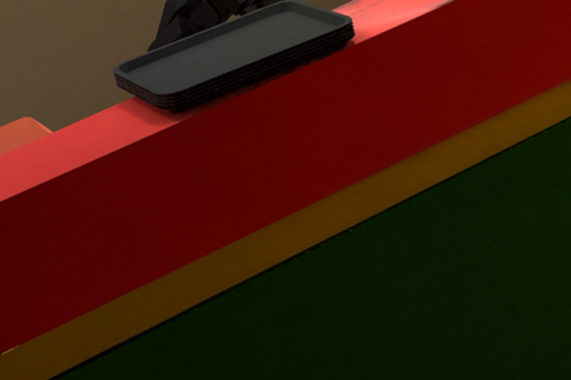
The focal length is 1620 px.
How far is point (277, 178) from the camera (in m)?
3.555
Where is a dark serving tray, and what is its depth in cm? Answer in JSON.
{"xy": [198, 50], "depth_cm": 369.2}
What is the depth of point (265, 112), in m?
3.494
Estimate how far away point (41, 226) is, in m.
3.324
